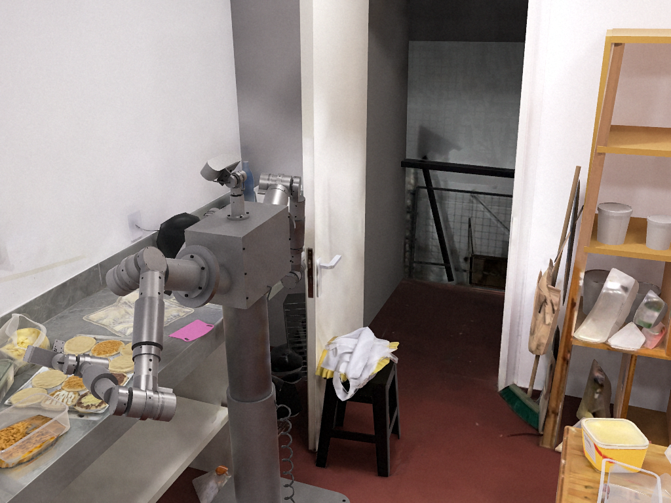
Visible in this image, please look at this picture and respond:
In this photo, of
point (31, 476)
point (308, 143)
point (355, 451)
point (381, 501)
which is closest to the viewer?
point (31, 476)

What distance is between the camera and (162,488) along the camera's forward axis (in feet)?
7.823

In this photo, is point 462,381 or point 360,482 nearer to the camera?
point 360,482

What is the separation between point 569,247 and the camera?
2.813 metres

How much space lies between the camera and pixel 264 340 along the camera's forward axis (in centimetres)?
202.5

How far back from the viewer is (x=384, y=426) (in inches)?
114.25

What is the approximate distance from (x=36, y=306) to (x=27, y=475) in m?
0.859

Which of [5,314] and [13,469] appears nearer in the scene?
[13,469]

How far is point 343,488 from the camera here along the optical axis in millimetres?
2902

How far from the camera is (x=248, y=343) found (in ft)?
6.540

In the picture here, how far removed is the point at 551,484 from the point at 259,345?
164.9 centimetres

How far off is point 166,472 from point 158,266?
3.908 feet

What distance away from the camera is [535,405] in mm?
3325

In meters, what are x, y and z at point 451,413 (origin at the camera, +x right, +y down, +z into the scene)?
(0.593, 0.832, 3.400)

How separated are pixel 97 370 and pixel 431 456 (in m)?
2.006

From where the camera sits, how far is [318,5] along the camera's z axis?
8.008 feet

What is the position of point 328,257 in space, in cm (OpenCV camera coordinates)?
(-3.0, 2.8, 293.8)

